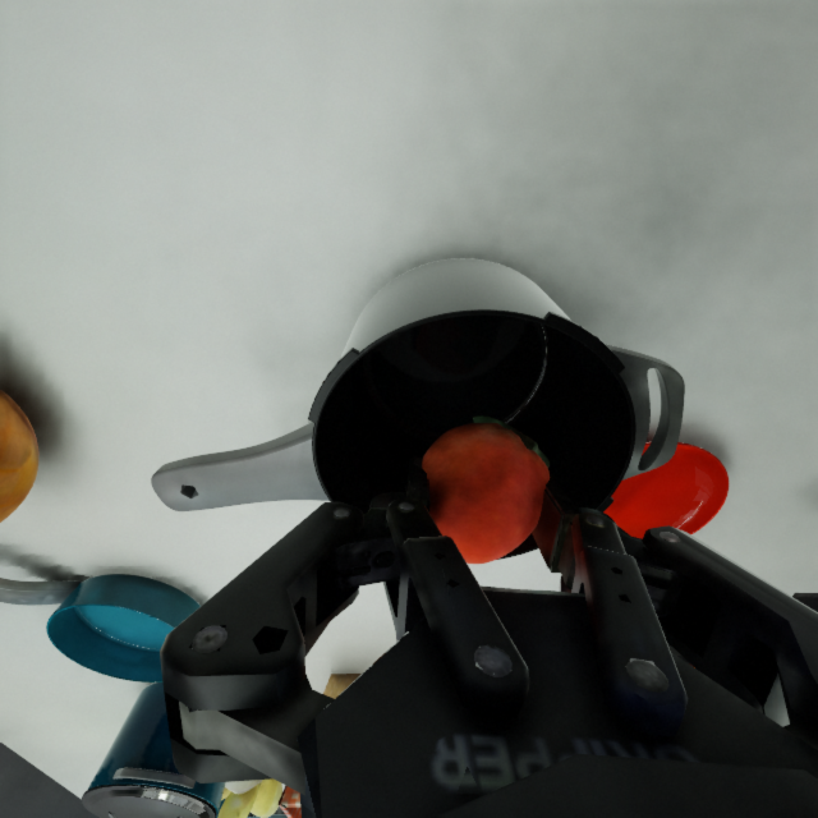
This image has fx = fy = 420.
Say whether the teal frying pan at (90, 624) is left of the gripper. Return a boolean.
true

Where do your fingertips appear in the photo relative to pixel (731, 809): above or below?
above

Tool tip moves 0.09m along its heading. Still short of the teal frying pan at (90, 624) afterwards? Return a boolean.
true

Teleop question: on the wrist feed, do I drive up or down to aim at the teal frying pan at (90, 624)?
down

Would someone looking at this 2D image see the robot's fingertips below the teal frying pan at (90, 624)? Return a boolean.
false

